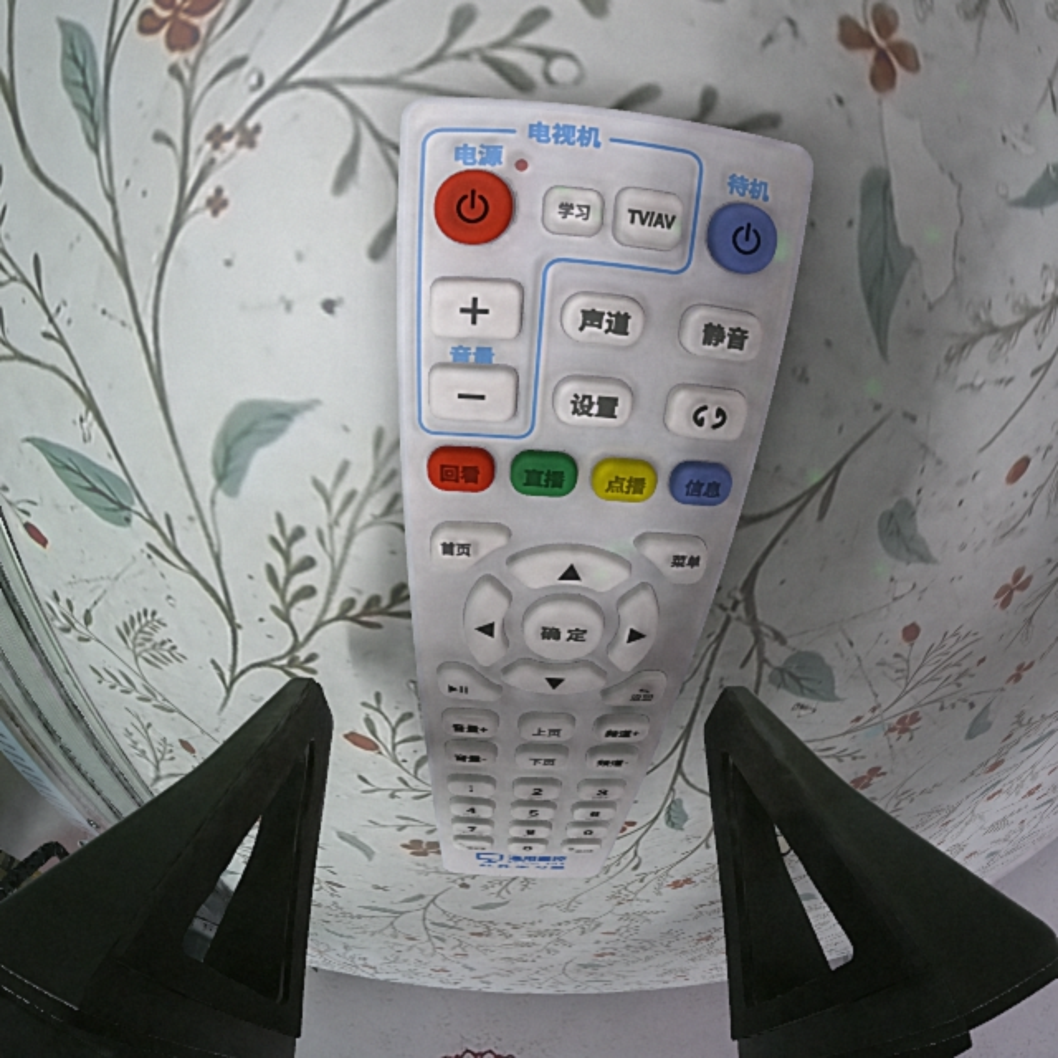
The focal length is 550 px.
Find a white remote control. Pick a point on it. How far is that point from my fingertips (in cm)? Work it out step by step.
Where the fingertips would meet: pixel (519, 716), depth: about 10.2 cm
White remote control: pixel (569, 333), depth: about 5.9 cm
Forward = object depth - fingertip depth = 5.9 - 10.2 = -4.3 cm
Right of the fingertips: about 0.6 cm
Down from the fingertips: about -5.8 cm
Total distance = sqrt(forward^2 + right^2 + down^2) = sqrt((-4.3)^2 + 0.6^2 + (-5.8)^2) = 7.2 cm
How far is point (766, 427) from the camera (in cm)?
8.5
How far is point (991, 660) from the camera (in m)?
0.125
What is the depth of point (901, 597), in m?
0.108
